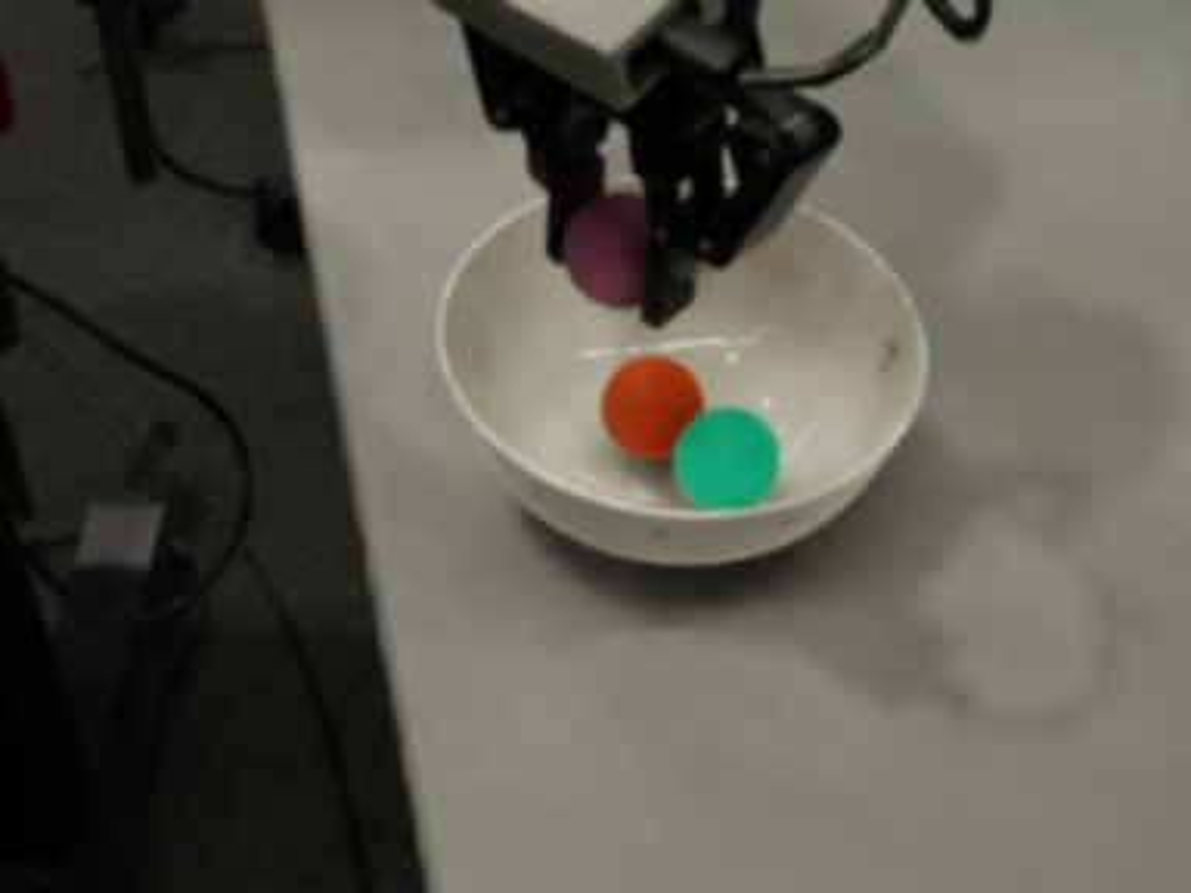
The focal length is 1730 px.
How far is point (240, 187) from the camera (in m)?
1.835
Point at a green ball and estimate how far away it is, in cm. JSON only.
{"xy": [724, 448], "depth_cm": 62.7}
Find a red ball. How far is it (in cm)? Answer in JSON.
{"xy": [659, 410], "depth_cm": 64.4}
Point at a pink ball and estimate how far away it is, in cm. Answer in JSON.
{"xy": [615, 243], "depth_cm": 56.3}
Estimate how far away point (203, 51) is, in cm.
199.2
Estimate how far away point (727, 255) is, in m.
0.528
